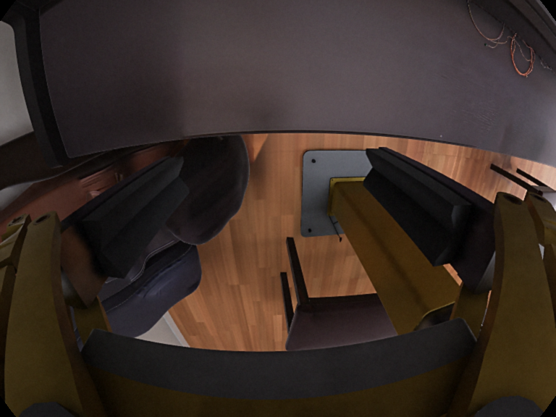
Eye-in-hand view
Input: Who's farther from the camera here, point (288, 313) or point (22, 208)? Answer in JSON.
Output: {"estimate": "point (288, 313)"}
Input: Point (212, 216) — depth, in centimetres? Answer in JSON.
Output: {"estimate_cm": 71.5}
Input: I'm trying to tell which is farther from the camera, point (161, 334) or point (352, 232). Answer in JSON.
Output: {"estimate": "point (161, 334)"}
